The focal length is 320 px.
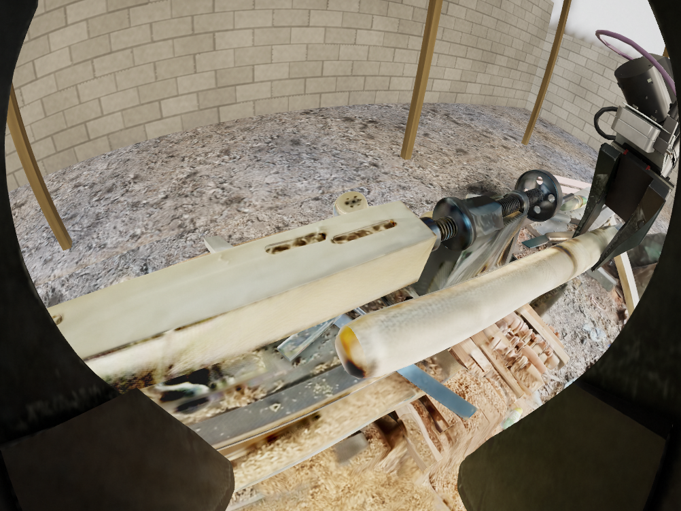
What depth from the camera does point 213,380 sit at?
37.6 centimetres

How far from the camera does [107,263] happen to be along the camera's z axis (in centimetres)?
149.5

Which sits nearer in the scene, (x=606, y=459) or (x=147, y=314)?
(x=606, y=459)

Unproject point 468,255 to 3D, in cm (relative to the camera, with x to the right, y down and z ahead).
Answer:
(17.7, 0.0, 41.3)

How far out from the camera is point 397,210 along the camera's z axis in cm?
34.1

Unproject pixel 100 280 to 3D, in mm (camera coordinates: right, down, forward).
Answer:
(-1338, 140, 1408)

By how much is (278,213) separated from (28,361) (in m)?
1.937

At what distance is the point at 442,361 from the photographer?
472 mm

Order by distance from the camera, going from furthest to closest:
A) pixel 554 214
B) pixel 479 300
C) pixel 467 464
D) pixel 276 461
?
1. pixel 554 214
2. pixel 276 461
3. pixel 479 300
4. pixel 467 464

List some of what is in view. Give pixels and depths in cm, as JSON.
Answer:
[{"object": "flat metal bar", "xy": [461, 406], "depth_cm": 37.3}, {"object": "long scorched rod", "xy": [373, 352], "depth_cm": 13.1}, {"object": "mortised wooden post", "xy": [204, 305], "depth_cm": 23.0}]

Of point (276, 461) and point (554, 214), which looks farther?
point (554, 214)

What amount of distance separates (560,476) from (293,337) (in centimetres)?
41.4

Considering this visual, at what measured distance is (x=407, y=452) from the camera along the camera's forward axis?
0.786 m

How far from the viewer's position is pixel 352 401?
418mm

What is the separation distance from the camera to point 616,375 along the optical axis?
0.029 metres

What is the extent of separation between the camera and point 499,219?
1.305 ft

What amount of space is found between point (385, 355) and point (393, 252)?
0.170 meters

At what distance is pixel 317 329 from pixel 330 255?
19.2 cm
